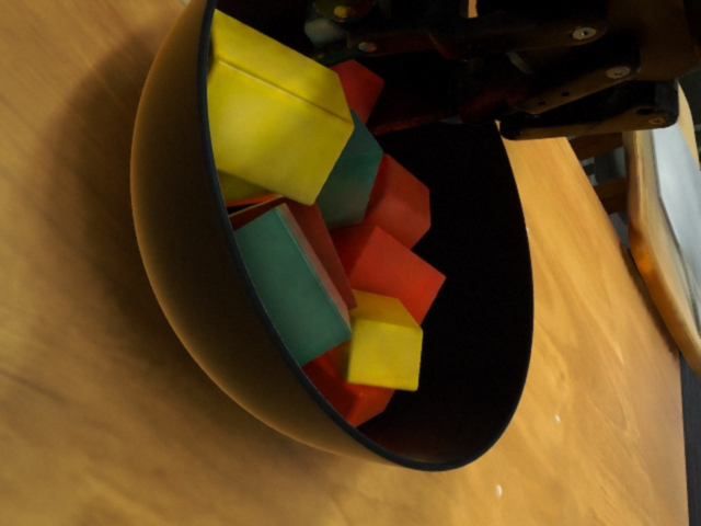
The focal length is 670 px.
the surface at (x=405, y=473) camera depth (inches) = 11.3
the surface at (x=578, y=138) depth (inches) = 42.0
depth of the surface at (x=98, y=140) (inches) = 8.0
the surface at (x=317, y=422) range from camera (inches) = 6.4
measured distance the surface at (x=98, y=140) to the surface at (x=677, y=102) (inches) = 7.3
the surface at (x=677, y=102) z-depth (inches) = 8.7
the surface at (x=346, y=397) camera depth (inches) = 8.2
